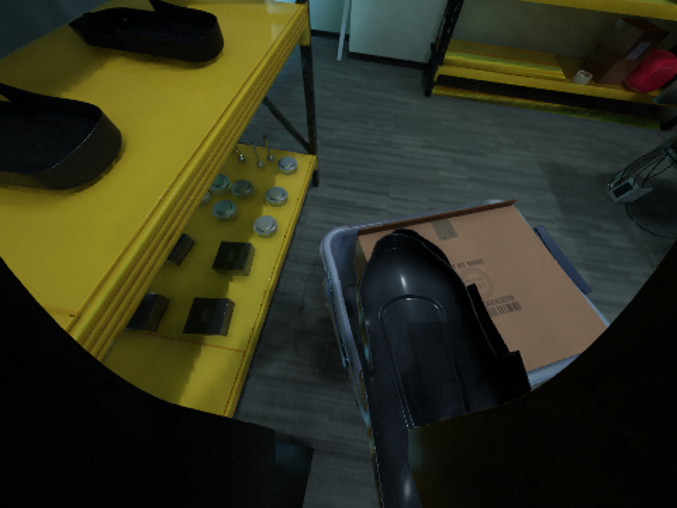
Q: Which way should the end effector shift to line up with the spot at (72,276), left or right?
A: Left
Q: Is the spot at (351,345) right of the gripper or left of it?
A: Right
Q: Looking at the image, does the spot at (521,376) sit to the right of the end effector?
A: Yes
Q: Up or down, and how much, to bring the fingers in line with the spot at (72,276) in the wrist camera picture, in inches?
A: 1.5 inches up
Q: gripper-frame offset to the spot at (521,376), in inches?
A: 6.2 inches right; 1.7 inches down; 4.6 inches forward
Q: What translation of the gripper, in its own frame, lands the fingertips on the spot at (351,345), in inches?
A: 0.5 inches right; 4.8 inches down; 14.5 inches forward
